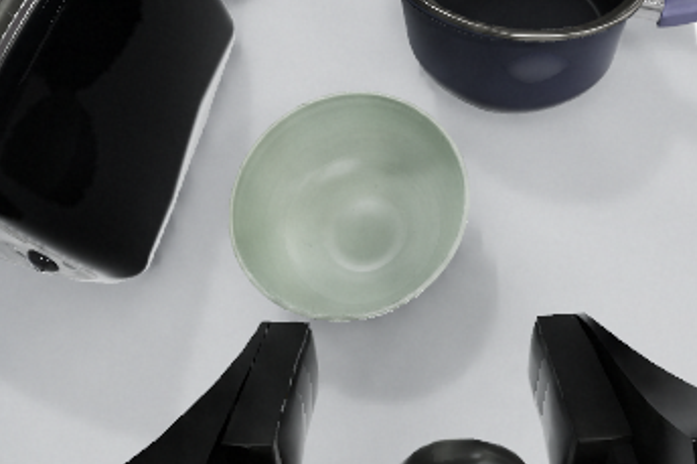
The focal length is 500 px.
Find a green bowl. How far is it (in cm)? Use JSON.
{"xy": [339, 203], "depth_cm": 31.5}
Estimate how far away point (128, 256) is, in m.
0.29
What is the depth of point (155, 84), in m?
0.28
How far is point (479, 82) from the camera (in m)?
0.29
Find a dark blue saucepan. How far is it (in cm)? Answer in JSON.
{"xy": [503, 84], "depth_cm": 28.8}
